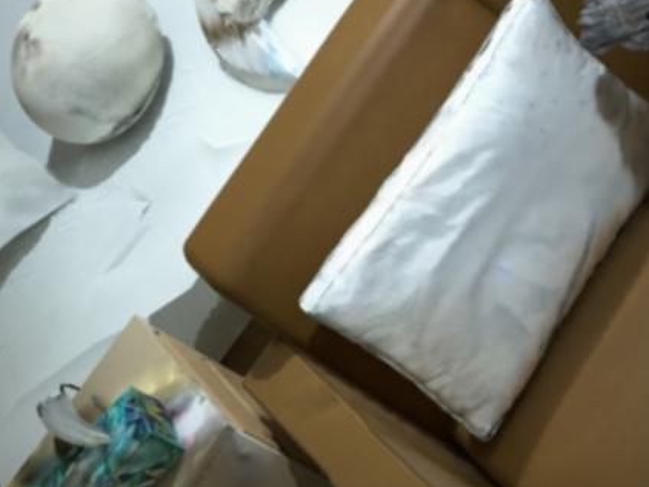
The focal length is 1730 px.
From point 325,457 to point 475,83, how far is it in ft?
1.898

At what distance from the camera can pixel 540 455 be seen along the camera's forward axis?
2519 mm

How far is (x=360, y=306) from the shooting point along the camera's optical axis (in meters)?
2.465

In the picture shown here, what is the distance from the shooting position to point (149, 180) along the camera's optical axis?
10.462 feet

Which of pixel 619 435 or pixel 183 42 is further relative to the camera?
pixel 183 42

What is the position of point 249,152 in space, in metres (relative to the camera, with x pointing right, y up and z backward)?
(-0.115, 0.140, -2.683)

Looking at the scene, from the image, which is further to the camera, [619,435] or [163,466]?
[163,466]

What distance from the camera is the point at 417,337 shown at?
8.154ft

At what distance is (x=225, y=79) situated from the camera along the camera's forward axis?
3157mm

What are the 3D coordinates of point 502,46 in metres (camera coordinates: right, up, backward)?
(0.251, 0.278, -2.444)

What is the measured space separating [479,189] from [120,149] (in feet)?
3.489

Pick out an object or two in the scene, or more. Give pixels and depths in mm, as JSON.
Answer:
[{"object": "white pillow", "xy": [463, 212], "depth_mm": 2442}, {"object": "round cushion", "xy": [68, 57], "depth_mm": 3159}]

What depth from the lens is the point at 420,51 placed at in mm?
2590

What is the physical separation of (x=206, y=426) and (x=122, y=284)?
533mm

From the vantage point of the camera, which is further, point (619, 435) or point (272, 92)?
point (272, 92)

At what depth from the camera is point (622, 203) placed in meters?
2.557

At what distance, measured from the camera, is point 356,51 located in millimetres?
2609

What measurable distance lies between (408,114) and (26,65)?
0.916m
